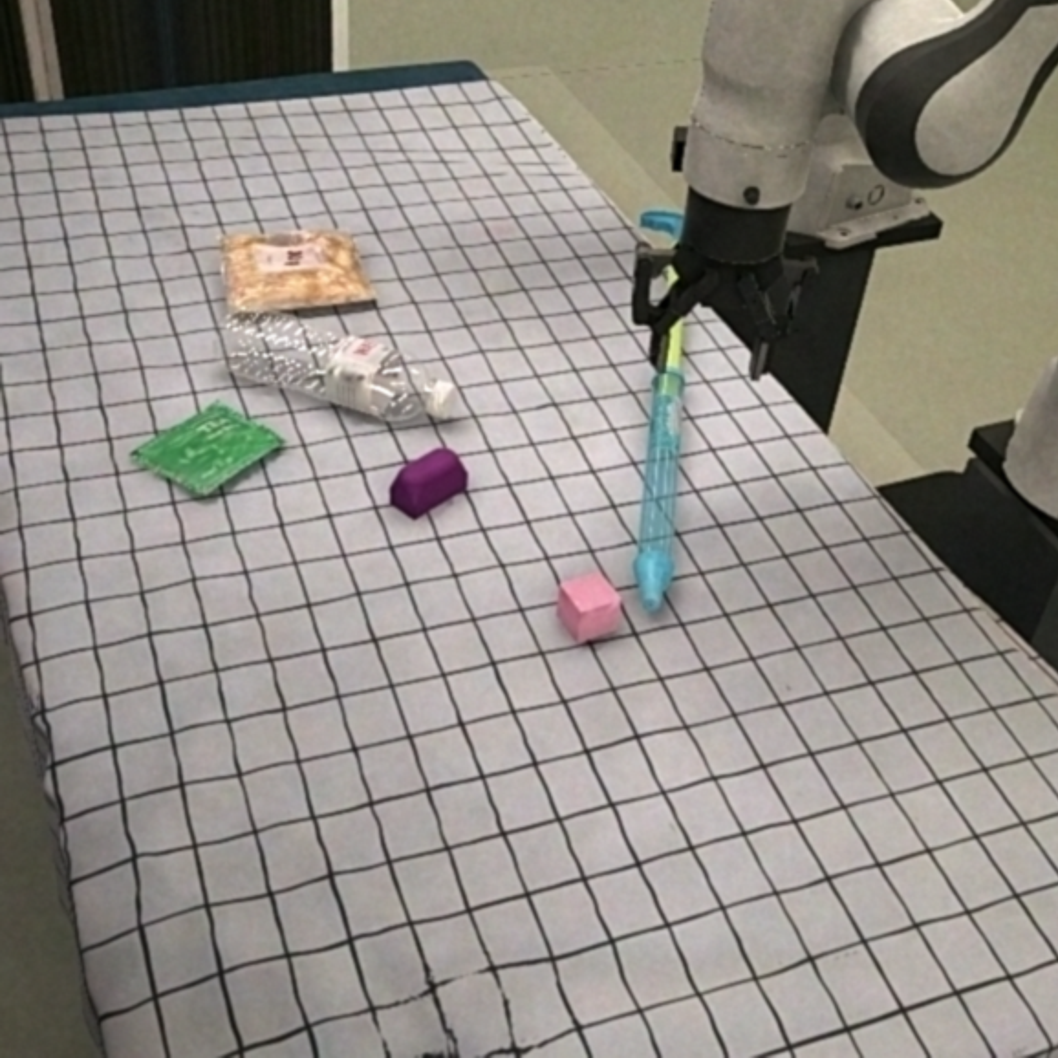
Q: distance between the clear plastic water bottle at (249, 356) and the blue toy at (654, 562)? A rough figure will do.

42 cm or so.

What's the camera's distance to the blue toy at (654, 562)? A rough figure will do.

108 cm from the camera.

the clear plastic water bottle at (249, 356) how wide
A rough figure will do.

Around 6 cm, I'd say.

